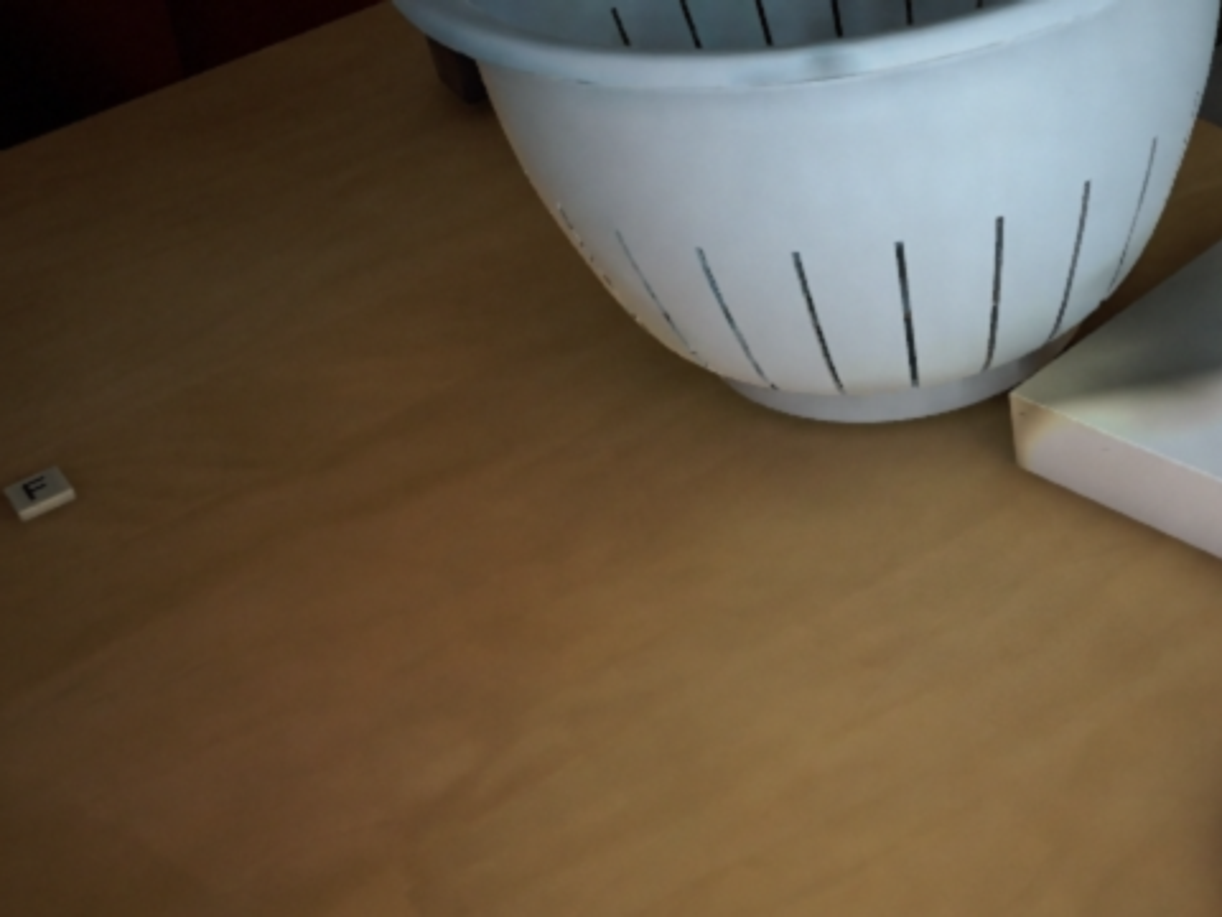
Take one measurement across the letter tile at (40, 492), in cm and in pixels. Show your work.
Real span ≈ 1.9 cm
Edges: (10, 506), (66, 481)
Apparent span = √((66 − 10)² + (506 − 481)²) = 61 px
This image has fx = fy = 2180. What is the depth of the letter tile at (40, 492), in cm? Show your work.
Depth = focal length × real span ÷ apparent span = 2180 × 1.9 ÷ 61 = 67.9 cm
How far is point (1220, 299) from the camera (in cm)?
66.0
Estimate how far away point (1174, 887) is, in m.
0.512
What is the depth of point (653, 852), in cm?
54.5
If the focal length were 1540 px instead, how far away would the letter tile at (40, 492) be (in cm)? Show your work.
Depth = focal length × real span ÷ apparent span = 1540 × 1.9 ÷ 61 = 48.0 cm
